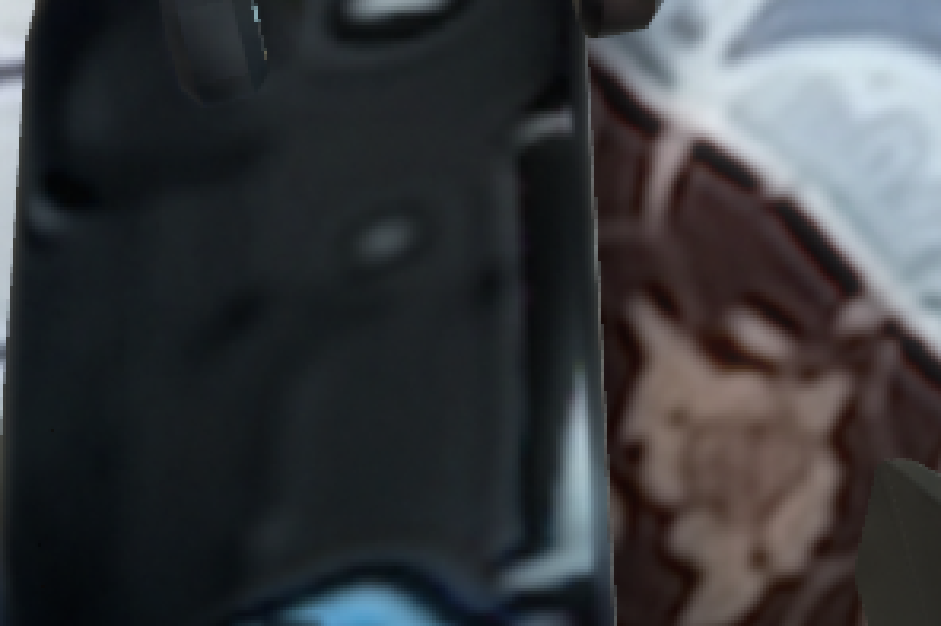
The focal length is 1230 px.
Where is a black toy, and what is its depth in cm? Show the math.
Position in the image: (395, 160)
Edges: (16, 215), (597, 252)
Size in the image = √((597 - 16)² + (252 - 215)²) = 582 px
True size ≈ 6.6 cm
Distance from the camera = focal length · true size / size in the image = 1230 · 6.6 / 582 = 13.9 cm
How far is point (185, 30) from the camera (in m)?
0.133
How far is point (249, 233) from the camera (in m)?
0.137
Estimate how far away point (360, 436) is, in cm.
13.5
